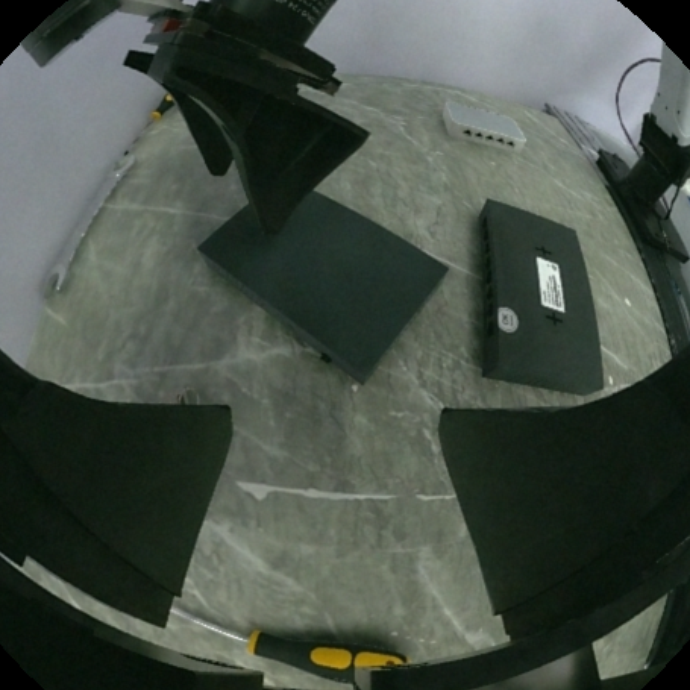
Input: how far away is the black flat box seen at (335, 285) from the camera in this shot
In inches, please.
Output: It's roughly 7.7 inches from the lens.
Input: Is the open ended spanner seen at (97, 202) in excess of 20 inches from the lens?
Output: No.
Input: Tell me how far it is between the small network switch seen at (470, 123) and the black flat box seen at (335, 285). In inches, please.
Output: 11.8 inches
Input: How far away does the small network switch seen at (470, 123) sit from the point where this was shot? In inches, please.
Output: Close to 11.4 inches.
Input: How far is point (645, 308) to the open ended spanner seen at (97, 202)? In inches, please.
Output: Roughly 25.8 inches in a straight line.
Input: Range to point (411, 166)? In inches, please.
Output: Maybe 11.1 inches.
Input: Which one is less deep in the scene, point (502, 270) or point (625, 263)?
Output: Going with point (502, 270).
